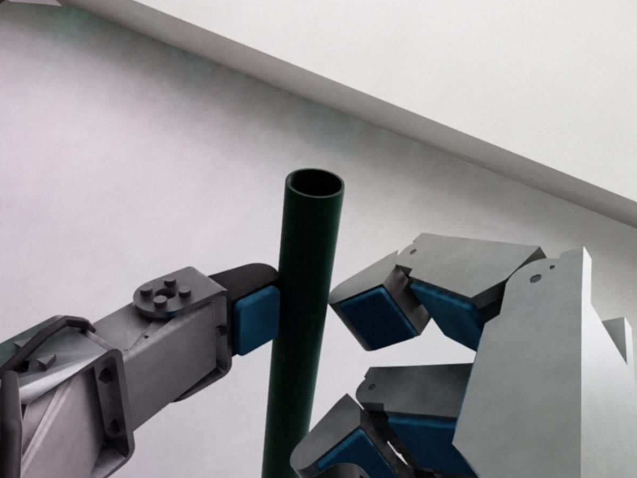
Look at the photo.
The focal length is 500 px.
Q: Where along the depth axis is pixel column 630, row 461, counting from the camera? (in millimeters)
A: 91 mm
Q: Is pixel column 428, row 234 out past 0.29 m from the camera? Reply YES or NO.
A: NO
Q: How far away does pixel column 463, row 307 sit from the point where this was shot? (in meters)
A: 0.130 m
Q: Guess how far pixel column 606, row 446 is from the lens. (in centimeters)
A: 8.5 cm
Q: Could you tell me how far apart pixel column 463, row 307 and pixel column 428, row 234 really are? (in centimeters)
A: 4.8 cm
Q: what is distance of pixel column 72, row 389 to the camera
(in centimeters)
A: 11.8 cm
